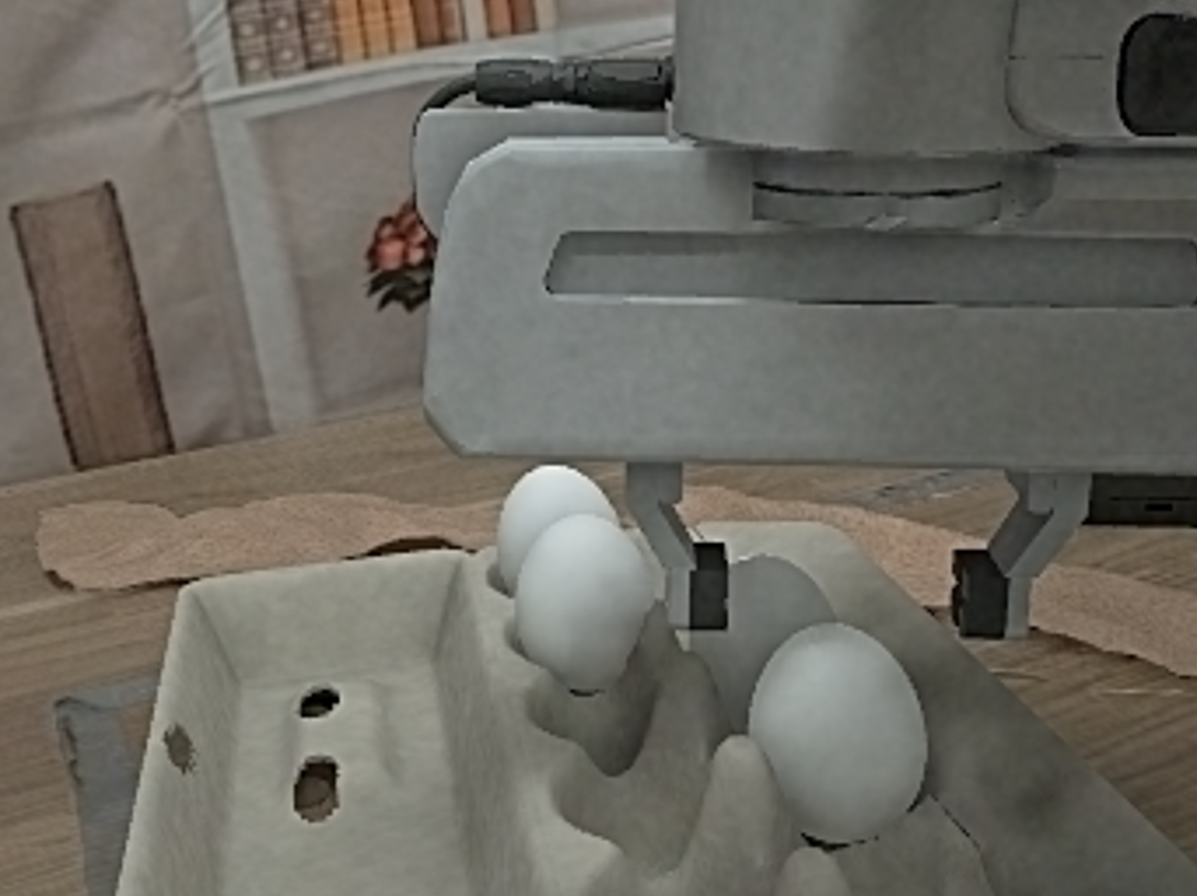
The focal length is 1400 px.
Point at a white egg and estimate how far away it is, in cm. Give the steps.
Pixel: (866, 719)
Edges: (791, 637), (890, 822)
Size in the image = sqrt((890 - 791)^2 + (822 - 637)^2) = 210 px
True size: about 4.9 cm
Distance from the camera = focal length * true size / size in the image = 1400 * 4.9 / 210 = 32.7 cm
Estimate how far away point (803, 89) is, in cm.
27.8
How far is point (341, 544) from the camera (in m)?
0.597
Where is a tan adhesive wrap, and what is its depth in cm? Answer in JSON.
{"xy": [1191, 635], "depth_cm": 47.7}
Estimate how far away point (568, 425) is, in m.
0.320
